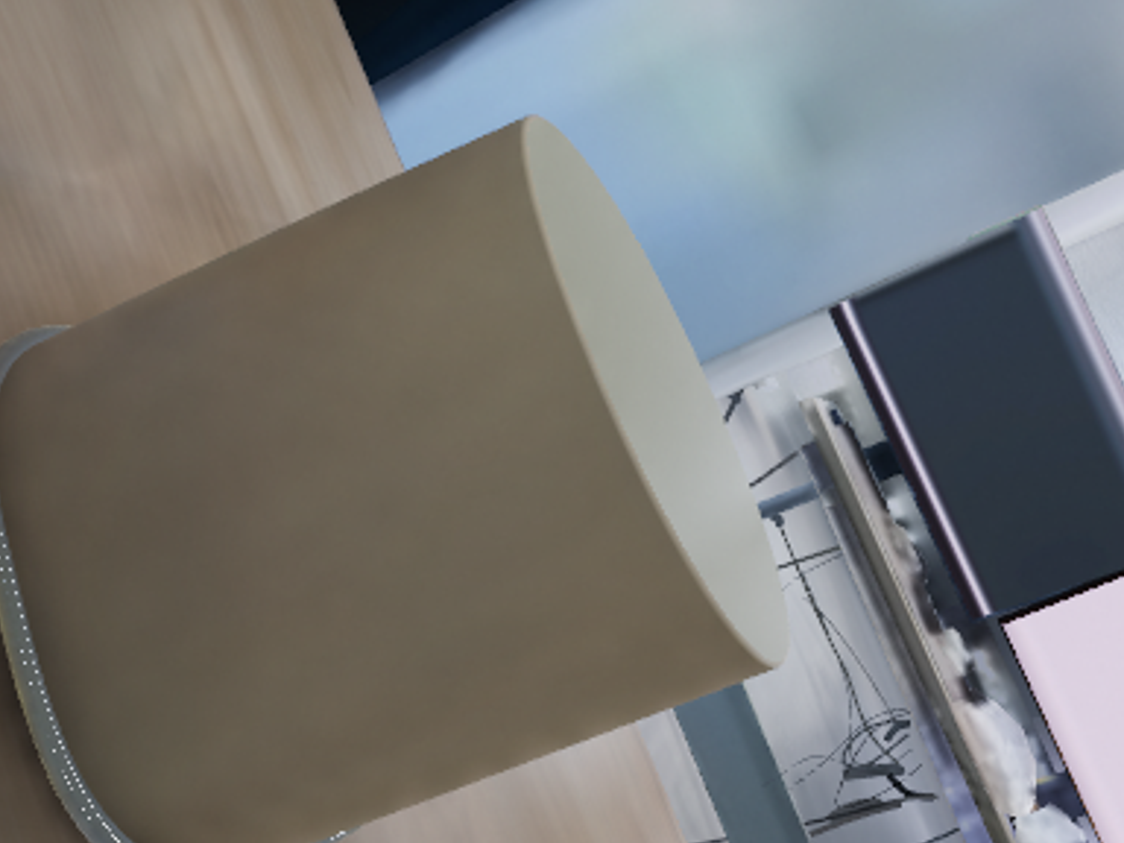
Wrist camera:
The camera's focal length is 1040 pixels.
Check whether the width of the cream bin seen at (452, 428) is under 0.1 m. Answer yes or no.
No
